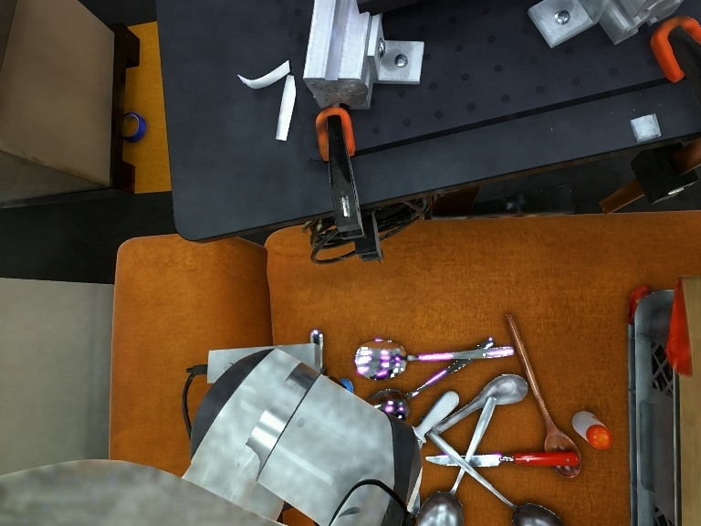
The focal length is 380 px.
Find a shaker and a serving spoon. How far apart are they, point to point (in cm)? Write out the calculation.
Shaker: at (592, 428), depth ≈ 48.9 cm
Serving spoon: at (381, 367), depth ≈ 59.6 cm
Offset in the image plane ≈ 26.9 cm
Depth offset = 59.6 - 48.9 = 10.7 cm
Total distance = √(offset in the image plane² + depth offset²) = √(26.9² + 10.7²) = 28.9 cm
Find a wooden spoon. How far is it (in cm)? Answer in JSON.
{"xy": [553, 436], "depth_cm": 53.7}
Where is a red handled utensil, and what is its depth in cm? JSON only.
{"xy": [573, 461], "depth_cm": 52.2}
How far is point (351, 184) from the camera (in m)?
0.28
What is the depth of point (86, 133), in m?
1.11
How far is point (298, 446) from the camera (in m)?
0.27
